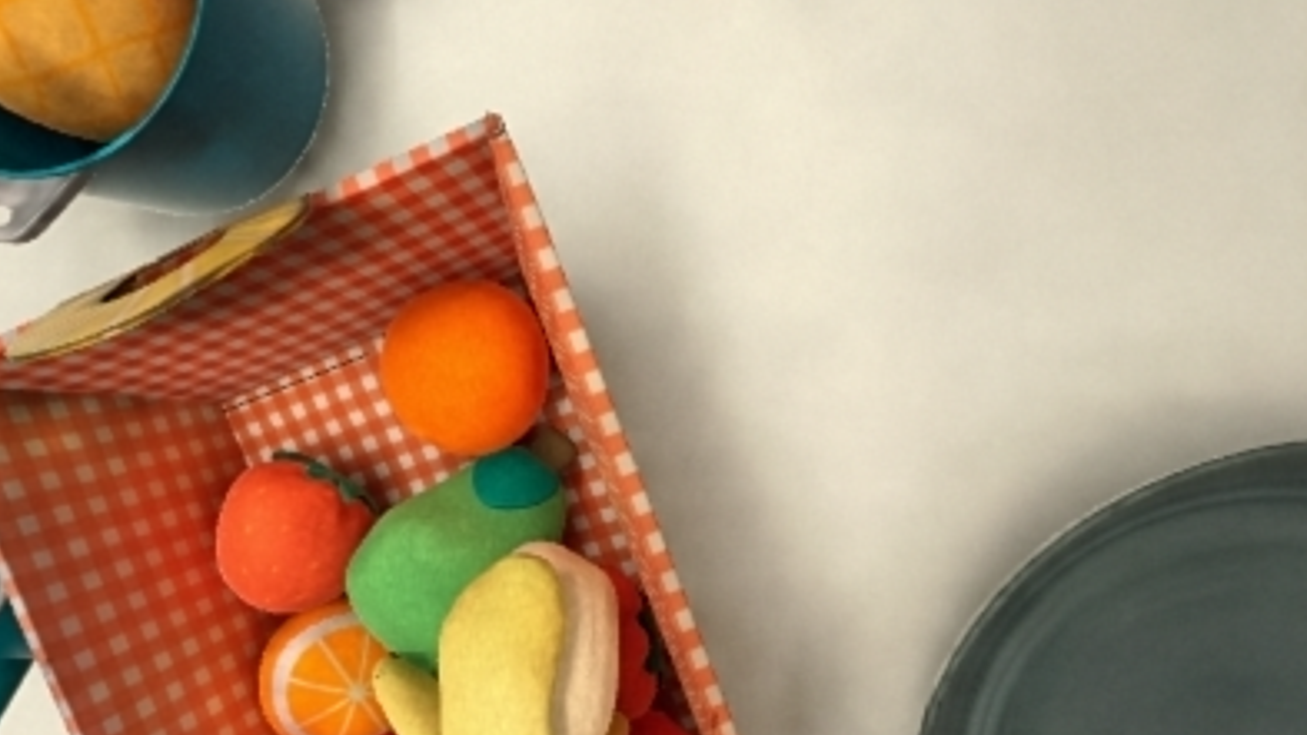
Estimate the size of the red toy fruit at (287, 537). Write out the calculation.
Actual size ≈ 5.1 cm
Endpoints: (255, 605), (322, 465)
Apparent size = √((322 - 255)² + (605 - 465)²) = 155 px
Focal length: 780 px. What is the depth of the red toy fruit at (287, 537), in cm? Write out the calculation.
Distance from the camera = focal length · actual size / apparent size = 780 · 5.1 / 155 = 25.7 cm
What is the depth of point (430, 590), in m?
0.234
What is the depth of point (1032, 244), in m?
0.266
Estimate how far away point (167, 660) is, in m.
0.249
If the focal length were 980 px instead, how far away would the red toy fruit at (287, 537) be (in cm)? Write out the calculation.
Distance from the camera = focal length · actual size / apparent size = 980 · 5.1 / 155 = 32.2 cm
